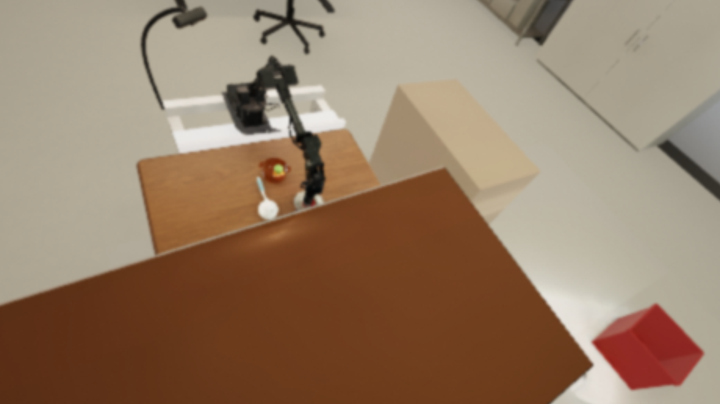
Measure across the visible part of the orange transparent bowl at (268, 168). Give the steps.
Actual size: about 10.6 cm
Edge pixels: (261, 170), (291, 170)
Size in pixels = 291 - 261 = 30 px
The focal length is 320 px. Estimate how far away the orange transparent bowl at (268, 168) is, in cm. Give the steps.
Distance from the camera = focal length * actual size / size in pixels = 320 * 10.6 / 30 = 113.1 cm
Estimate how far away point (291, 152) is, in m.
1.165
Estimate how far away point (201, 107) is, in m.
1.185
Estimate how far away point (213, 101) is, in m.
1.199
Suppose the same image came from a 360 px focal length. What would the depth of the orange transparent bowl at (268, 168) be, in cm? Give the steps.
Distance from the camera = focal length * actual size / size in pixels = 360 * 10.6 / 30 = 127.2 cm
